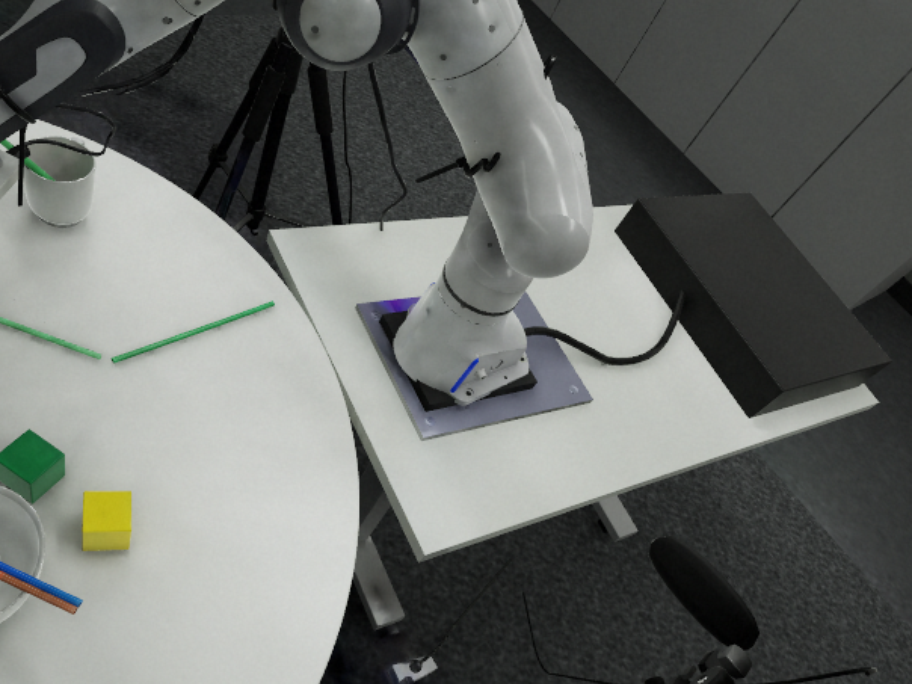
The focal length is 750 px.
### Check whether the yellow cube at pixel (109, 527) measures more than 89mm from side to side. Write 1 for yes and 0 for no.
0

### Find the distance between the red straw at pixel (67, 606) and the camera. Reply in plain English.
707mm from the camera.

